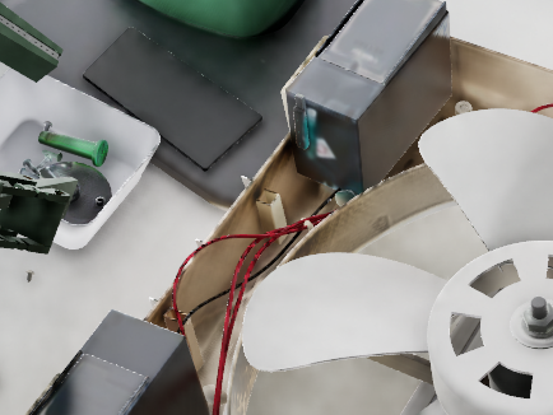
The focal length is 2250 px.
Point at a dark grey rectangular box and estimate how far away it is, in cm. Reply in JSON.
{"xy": [362, 102], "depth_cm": 122.4}
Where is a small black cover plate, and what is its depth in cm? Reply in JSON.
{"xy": [191, 129], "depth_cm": 135.0}
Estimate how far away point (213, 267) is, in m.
1.234
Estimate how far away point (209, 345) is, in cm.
123.0
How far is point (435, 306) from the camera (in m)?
1.109
